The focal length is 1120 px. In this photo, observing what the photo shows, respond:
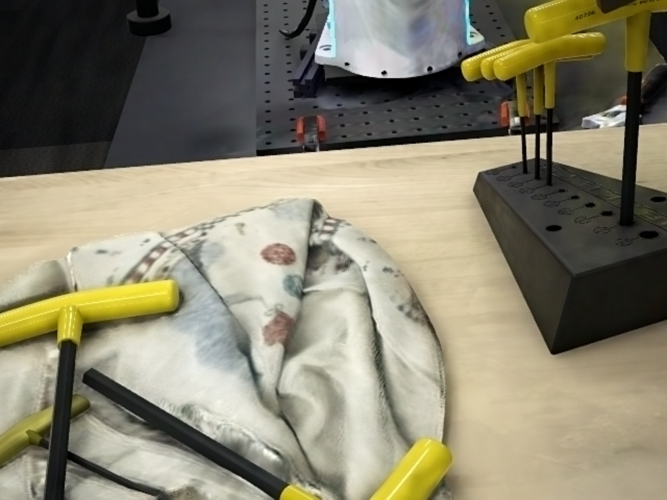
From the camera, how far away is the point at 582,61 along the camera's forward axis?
1.271m

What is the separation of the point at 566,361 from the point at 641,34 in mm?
186

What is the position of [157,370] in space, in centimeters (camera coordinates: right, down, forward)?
(-9.9, 6.8, 63.4)

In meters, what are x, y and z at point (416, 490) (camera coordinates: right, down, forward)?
(0.039, 0.112, 0.525)

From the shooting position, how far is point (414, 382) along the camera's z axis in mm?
618

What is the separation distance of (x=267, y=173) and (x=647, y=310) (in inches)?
12.59

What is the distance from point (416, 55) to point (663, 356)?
60.9 centimetres

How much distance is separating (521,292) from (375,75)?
53.8 centimetres

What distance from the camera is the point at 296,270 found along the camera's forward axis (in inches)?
27.51

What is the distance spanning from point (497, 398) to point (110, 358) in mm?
222

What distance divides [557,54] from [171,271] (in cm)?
27.6

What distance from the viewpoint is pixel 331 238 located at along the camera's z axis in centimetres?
72.5

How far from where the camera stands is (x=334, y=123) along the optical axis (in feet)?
3.795

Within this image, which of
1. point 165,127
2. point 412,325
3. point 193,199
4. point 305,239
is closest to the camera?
point 412,325

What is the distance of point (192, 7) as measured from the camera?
151.8 centimetres

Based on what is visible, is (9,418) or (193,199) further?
(193,199)

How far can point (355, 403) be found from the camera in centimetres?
59.4

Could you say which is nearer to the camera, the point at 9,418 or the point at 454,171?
the point at 9,418

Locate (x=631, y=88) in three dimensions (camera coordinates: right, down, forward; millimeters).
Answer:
(168, -91, 631)

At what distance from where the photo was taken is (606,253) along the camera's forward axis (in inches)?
25.18

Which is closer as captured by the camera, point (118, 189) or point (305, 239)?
point (305, 239)

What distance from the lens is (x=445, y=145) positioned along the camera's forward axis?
87.0cm

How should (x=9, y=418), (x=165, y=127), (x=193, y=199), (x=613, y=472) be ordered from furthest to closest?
1. (x=165, y=127)
2. (x=193, y=199)
3. (x=9, y=418)
4. (x=613, y=472)
